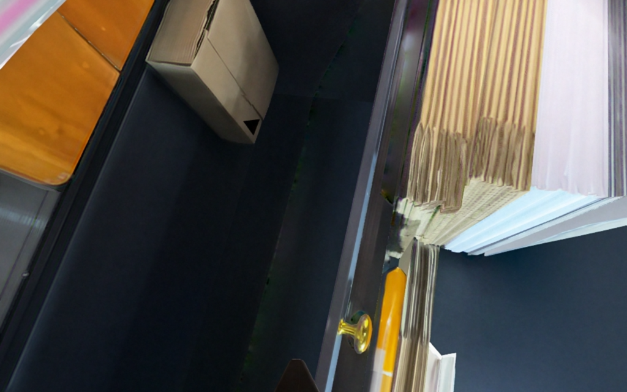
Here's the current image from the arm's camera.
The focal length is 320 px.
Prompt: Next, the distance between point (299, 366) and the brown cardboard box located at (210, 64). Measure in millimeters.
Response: about 377 millimeters

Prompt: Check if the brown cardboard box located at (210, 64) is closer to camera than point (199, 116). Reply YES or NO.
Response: YES

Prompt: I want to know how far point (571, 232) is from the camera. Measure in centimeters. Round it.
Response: about 28 centimeters

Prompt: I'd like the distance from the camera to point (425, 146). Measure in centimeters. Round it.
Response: about 24 centimeters

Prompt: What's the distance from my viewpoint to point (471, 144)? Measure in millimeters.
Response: about 233 millimeters

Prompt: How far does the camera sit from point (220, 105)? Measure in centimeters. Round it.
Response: about 43 centimeters

